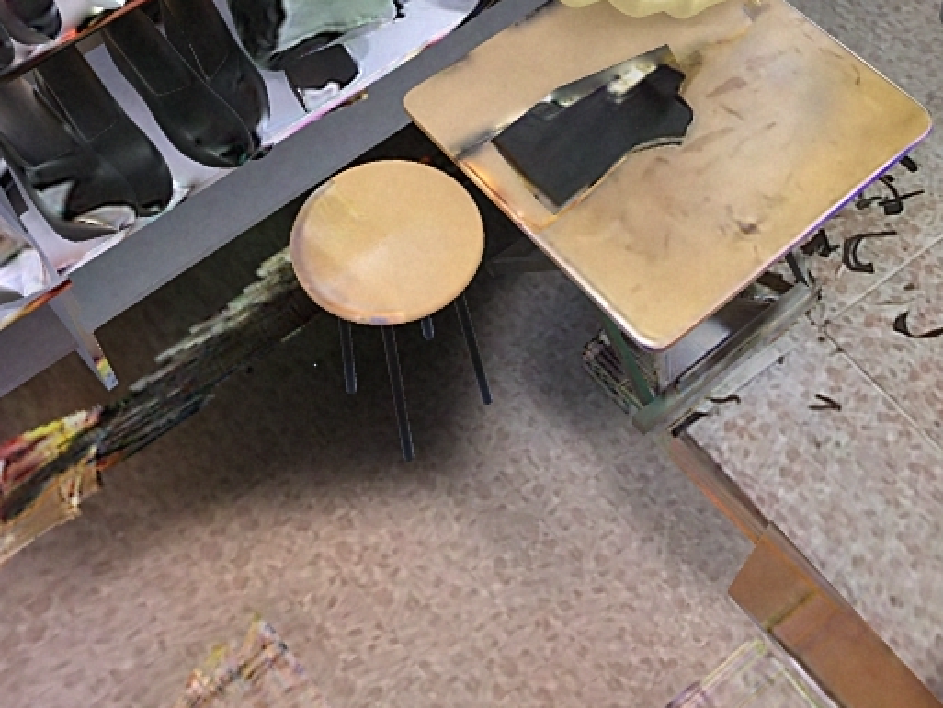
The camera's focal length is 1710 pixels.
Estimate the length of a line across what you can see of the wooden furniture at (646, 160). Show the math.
Real size ≈ 62.5 cm
Opposite edges: (530, 271), (803, 14)
Apparent size = √((803 − 530)² + (271 − 14)²) = 375 px
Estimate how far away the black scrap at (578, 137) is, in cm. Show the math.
Real size ≈ 31.8 cm
Opposite edges: (516, 174), (685, 74)
Apparent size = √((685 − 516)² + (174 − 74)²) = 196 px
Distance from the camera = focal length × real size ÷ apparent size = 1710 × 31.8 ÷ 196 = 277.4 cm
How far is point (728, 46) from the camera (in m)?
2.701
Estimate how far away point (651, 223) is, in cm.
252.0
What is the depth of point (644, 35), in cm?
272.6
